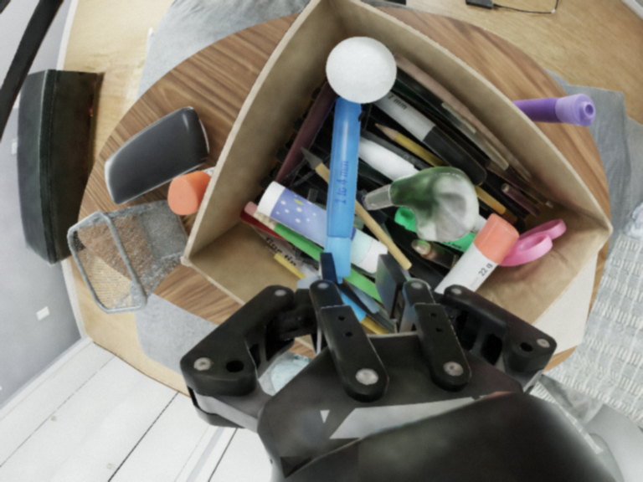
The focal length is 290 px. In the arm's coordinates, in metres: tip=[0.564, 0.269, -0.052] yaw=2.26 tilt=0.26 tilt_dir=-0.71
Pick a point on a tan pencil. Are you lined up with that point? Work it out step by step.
Tan pencil: pixel (366, 217)
Going straight down, the gripper lands at: (357, 250)
Gap right in the image ~ 0.003 m
Gap up in the image ~ 0.019 m
Image right, in the arm's axes = (cos(yaw), sin(yaw)) = (cos(2.26), sin(2.26)) = (-0.636, 0.772)
Image up, in the arm's axes = (-sin(yaw), cos(yaw)) = (-0.772, -0.636)
Move = gap right * image right + gap up * image up = 0.003 * (-0.636, 0.772) + 0.019 * (-0.772, -0.636) = (-0.017, -0.010) m
Target = tip + move = (0.564, 0.269) + (-0.017, -0.010) = (0.547, 0.259) m
Length of the move = sqrt((-0.017)**2 + (-0.010)**2) = 0.01972 m
Lined up (within 0.02 m)? 0.01972 < 0.02, so yes
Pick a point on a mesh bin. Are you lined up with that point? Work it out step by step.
Mesh bin: pixel (171, 238)
Going straight down, the gripper lands at: (357, 250)
Gap right in the image ~ -0.224 m
Gap up in the image ~ -0.049 m, ignoring height (the point only appears above the landing spot because of the viewpoint)
Image right, in the arm's axes = (cos(yaw), sin(yaw)) = (cos(2.26), sin(2.26)) = (-0.636, 0.772)
Image up, in the arm's axes = (-sin(yaw), cos(yaw)) = (-0.772, -0.636)
Move = gap right * image right + gap up * image up = -0.224 * (-0.636, 0.772) + (-0.049) * (-0.772, -0.636) = (0.180, -0.142) m
Target = tip + move = (0.564, 0.269) + (0.180, -0.142) = (0.744, 0.127) m
Length of the move = sqrt(0.180**2 + (-0.142)**2) = 0.229 m
Lined up (within 0.02 m)? 0.229 >= 0.02, so no
